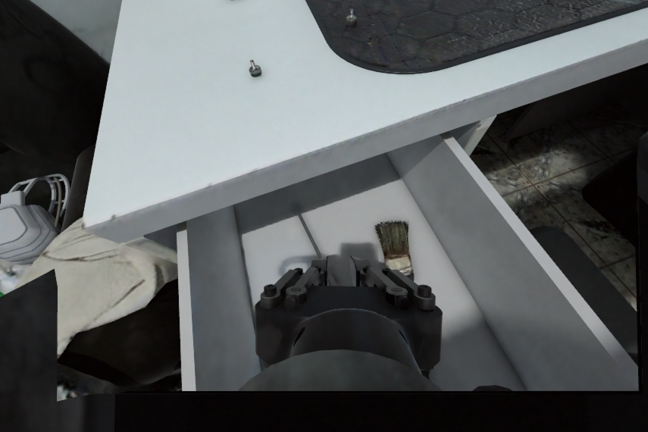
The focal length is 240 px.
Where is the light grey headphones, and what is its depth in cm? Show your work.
Position in the image: (27, 235)
Endpoints: (8, 262), (48, 175)
Apparent span = √((48 − 8)² + (262 − 175)²) = 96 px
Actual span ≈ 18.4 cm
Distance from the camera = focal length × actual span ÷ apparent span = 240 × 18.4 ÷ 96 = 46.0 cm
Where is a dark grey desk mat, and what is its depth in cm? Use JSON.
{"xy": [499, 7], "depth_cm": 23.3}
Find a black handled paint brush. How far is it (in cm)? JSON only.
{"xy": [392, 236], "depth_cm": 32.8}
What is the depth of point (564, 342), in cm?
18.3
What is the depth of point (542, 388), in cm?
22.5
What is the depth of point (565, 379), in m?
0.195
